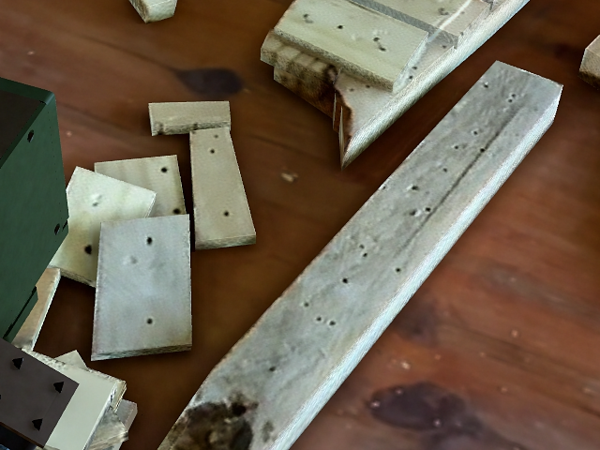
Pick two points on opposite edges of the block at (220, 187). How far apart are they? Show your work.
Actual size ≈ 2.8 cm
Opposite edges: (192, 190), (242, 185)
Size in the image = √((242 − 192)² + (190 − 185)²) = 50 px
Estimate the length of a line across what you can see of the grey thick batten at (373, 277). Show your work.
Actual size ≈ 5.0 cm
Opposite edges: (329, 241), (405, 304)
Size in the image = √((405 − 329)² + (304 − 241)²) = 99 px
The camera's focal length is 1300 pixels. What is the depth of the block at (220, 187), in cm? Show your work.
Depth = focal length × actual size ÷ size in the image = 1300 × 2.8 ÷ 50 = 72.8 cm
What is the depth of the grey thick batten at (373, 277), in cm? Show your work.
Depth = focal length × actual size ÷ size in the image = 1300 × 5.0 ÷ 99 = 65.7 cm
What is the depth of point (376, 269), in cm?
65.0
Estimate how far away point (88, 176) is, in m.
0.685
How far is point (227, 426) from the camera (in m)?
0.584
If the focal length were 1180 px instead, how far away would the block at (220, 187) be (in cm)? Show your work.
Depth = focal length × actual size ÷ size in the image = 1180 × 2.8 ÷ 50 = 66.1 cm
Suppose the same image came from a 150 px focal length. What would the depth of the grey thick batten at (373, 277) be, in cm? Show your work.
Depth = focal length × actual size ÷ size in the image = 150 × 5.0 ÷ 99 = 7.6 cm
